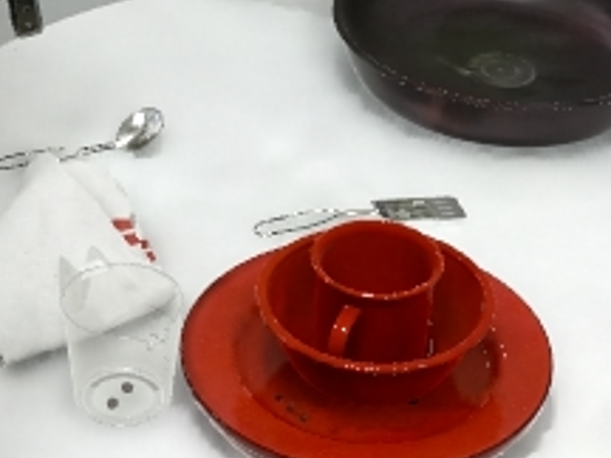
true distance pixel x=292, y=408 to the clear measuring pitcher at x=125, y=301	0.14 metres.
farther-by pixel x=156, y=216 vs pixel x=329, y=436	0.23 metres.
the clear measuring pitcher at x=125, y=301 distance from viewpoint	1.26 metres.
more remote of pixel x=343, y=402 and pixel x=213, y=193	Pixel x=213, y=193.
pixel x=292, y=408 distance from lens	1.24 metres.
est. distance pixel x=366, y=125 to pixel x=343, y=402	0.39 metres.
